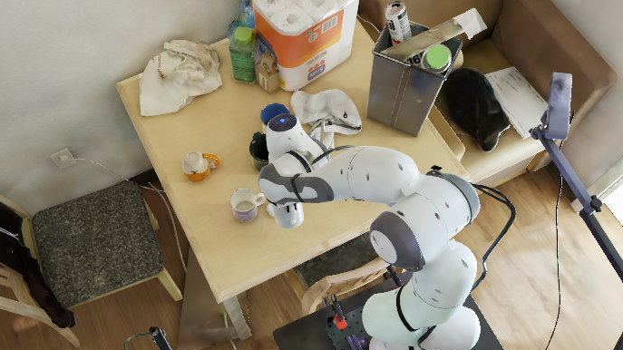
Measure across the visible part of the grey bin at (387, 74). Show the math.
Real size ≈ 20.9 cm
Opposite edges: (372, 59), (438, 90)
Apparent size = sqrt((438 - 372)^2 + (90 - 59)^2) = 73 px
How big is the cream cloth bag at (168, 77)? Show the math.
Real size ≈ 27.7 cm
Opposite edges: (140, 80), (219, 73)
Apparent size = sqrt((219 - 140)^2 + (80 - 73)^2) = 79 px
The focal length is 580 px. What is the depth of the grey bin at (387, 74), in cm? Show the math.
Depth = focal length * real size / apparent size = 580 * 20.9 / 73 = 166.1 cm
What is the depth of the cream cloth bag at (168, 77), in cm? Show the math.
Depth = focal length * real size / apparent size = 580 * 27.7 / 79 = 203.4 cm
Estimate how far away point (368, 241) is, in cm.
212.0
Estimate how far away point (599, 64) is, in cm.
209.4
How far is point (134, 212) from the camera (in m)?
2.202
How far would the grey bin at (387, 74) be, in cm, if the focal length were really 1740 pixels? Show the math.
Depth = focal length * real size / apparent size = 1740 * 20.9 / 73 = 498.2 cm
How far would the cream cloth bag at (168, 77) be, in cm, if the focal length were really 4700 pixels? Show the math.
Depth = focal length * real size / apparent size = 4700 * 27.7 / 79 = 1648.0 cm
